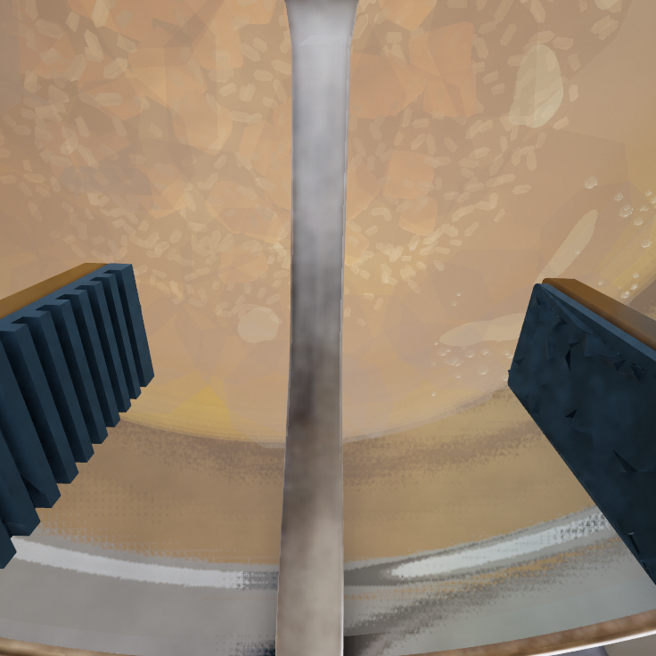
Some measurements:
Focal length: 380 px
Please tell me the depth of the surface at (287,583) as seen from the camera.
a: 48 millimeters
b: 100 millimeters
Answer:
b
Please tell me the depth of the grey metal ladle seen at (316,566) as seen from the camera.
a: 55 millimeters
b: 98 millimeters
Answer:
b
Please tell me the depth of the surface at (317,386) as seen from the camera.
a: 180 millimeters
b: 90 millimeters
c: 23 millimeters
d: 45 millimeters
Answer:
b
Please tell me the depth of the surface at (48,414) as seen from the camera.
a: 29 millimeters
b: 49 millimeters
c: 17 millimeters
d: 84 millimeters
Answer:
b
